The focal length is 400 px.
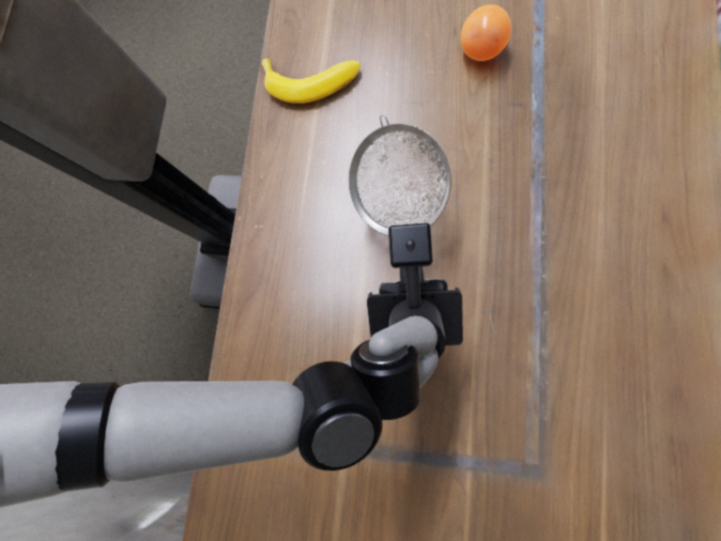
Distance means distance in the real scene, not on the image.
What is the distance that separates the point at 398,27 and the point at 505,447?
2.246 ft

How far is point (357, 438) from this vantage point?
0.287 metres

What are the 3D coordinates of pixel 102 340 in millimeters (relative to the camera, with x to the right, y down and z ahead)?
(-1013, 275, 1558)

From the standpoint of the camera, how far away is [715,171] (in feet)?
1.898

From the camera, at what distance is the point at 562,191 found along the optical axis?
23.50 inches

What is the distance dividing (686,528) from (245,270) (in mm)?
690

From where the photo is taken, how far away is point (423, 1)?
0.683 metres

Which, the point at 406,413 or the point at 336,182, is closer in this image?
the point at 406,413

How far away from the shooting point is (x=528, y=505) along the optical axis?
52.5cm

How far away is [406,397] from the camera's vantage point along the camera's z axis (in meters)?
0.328

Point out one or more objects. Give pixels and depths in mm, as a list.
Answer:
- yellow banana (305, 93): 640 mm
- silver sieve (365, 146): 518 mm
- orange (490, 37): 588 mm

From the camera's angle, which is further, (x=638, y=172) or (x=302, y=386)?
(x=638, y=172)

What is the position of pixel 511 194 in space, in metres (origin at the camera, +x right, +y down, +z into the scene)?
(0.230, -0.115, 0.604)

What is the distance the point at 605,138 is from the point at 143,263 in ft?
5.275

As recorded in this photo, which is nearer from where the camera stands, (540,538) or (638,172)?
(540,538)

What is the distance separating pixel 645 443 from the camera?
1.717 feet

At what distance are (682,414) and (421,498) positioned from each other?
363 millimetres

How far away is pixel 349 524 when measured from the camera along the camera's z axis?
543mm
